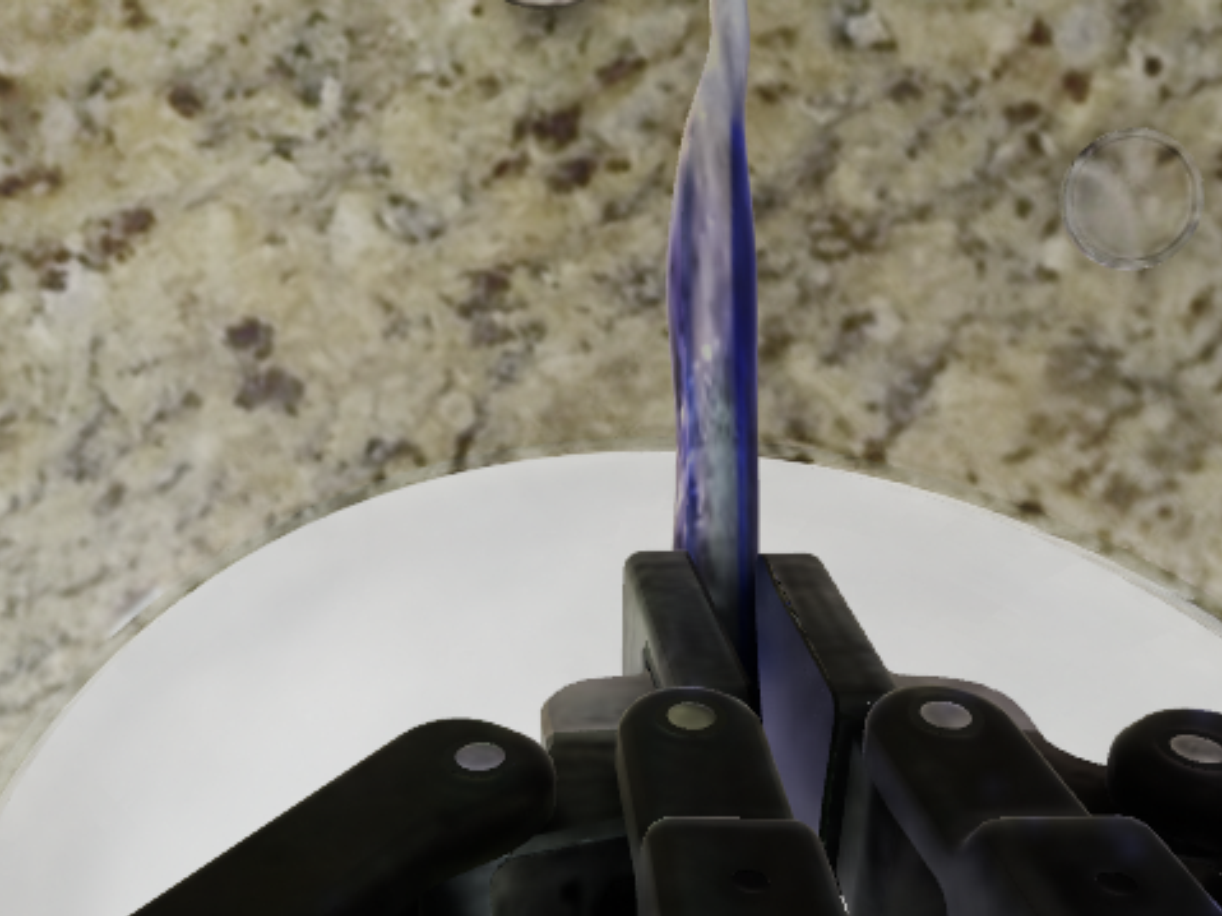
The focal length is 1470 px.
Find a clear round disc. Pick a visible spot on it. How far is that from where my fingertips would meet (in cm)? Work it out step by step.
Where the fingertips would meet: at (718, 628), depth ≈ 17.0 cm
Clear round disc: at (1116, 213), depth ≈ 28.2 cm
Ahead = object depth - fingertip depth = 28.2 - 17.0 = 11.2 cm
Right of the fingertips ≈ 10.0 cm
Down from the fingertips ≈ -7.4 cm
Straight-line distance = sqrt(ahead^2 + right^2 + down^2) = sqrt(11.2^2 + 10.0^2 + (-7.4)^2) = 16.7 cm
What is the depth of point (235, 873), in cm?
10.5
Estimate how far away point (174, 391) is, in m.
0.289
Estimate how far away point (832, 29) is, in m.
0.283
